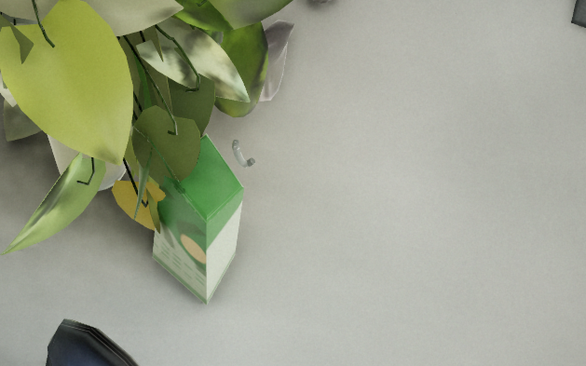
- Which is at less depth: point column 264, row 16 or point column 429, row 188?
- point column 264, row 16
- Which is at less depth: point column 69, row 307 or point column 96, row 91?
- point column 96, row 91
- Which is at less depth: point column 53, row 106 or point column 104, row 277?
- point column 53, row 106
